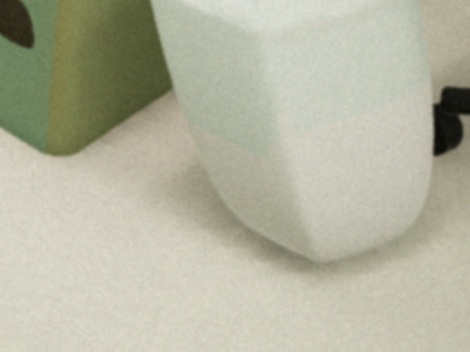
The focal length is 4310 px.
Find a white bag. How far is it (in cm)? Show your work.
Location: (278, 44)
Opposite edges: (174, 86), (421, 19)
Apparent size = sqrt((421 - 174)^2 + (86 - 19)^2) = 256 px
True size: about 26.8 cm
Depth = focal length * true size / apparent size = 4310 * 26.8 / 256 = 451.2 cm
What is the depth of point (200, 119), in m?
4.45
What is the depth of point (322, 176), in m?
4.41
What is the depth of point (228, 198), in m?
4.48
